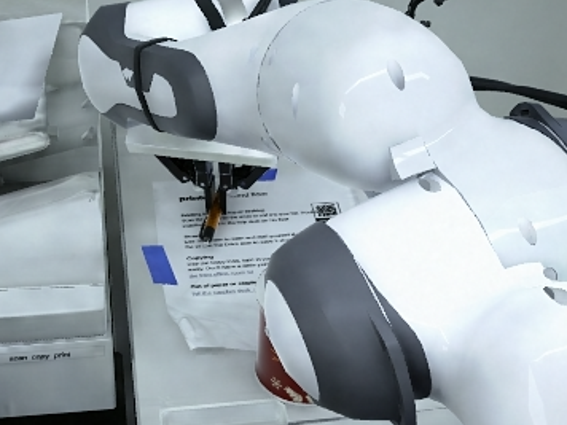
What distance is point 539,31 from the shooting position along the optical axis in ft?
5.449

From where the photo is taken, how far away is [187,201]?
1230 mm

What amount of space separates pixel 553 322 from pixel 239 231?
2.282 ft

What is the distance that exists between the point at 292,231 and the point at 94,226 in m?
0.207

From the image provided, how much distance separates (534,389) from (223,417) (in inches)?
20.69

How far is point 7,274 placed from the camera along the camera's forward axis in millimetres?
1069

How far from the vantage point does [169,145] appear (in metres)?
1.025

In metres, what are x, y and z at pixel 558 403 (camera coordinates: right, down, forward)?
(0.117, 0.081, 0.504)

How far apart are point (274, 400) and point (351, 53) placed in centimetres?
45.6

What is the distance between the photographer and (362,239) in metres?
0.585

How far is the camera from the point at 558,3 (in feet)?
5.381

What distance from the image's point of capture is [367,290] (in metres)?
0.567

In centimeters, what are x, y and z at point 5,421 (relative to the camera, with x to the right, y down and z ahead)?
(-27.6, 20.7, 116.4)

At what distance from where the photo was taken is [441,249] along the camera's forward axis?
0.575 m

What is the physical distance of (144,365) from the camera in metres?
1.031

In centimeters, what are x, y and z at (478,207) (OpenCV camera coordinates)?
(9.7, -0.2, 58.6)

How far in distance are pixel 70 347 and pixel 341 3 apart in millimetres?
479
